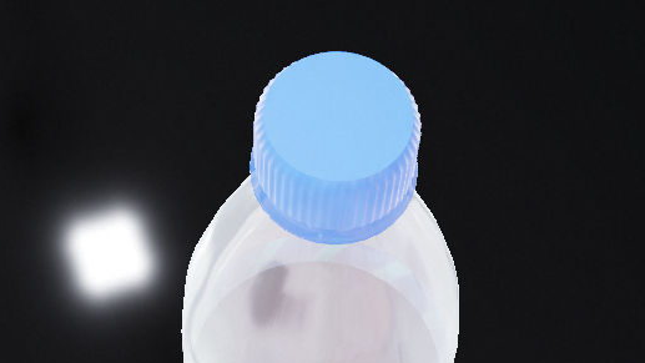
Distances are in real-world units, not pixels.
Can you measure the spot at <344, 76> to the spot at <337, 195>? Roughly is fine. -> They're about 2 centimeters apart.
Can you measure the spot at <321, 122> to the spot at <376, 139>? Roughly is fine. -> They're about 1 centimeter apart.
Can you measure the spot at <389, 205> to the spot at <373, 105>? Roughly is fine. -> They're about 2 centimeters apart.
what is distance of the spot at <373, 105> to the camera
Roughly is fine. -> Somewhere near 30 centimeters.
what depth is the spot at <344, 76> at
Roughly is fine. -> Estimated at 31 centimeters.
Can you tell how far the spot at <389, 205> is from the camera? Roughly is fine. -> Maybe 31 centimeters.
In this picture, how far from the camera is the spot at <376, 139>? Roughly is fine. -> It's about 30 centimeters away.
